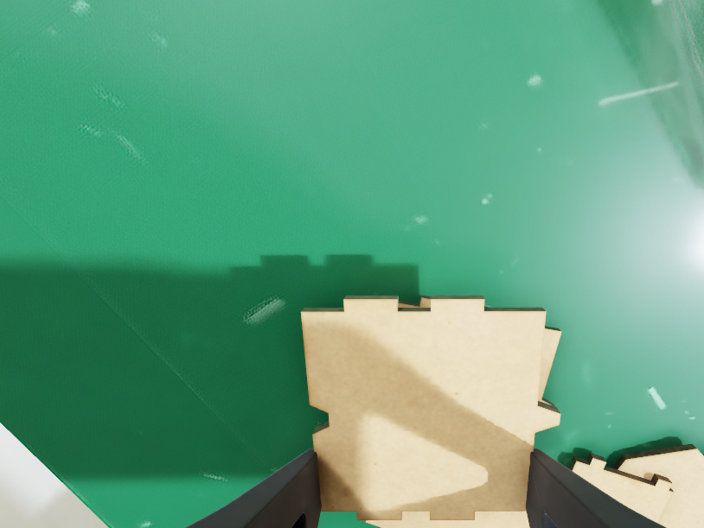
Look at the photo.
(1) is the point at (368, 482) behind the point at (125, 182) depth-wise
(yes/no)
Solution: No
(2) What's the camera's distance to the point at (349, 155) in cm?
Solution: 10.9 cm from the camera.
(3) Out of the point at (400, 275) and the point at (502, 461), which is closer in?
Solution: The point at (502, 461) is the nearer one.
